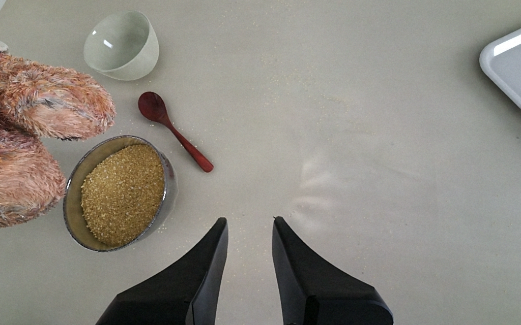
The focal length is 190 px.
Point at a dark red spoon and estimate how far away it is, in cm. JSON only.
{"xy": [151, 107], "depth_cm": 32.5}
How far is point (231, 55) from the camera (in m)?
0.33
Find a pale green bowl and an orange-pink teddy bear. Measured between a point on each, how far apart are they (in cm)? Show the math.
Pale green bowl: at (127, 32), depth ~ 35.0 cm
Orange-pink teddy bear: at (63, 108), depth ~ 13.9 cm
Difference in the image plane ~ 22.2 cm
Depth difference = 35.0 - 13.9 = 21.1 cm
Distance = sqrt(difference in the image plane**2 + depth difference**2) = sqrt(22.2**2 + 21.1**2) = 30.6 cm
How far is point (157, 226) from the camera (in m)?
0.22
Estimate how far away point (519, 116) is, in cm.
23.6
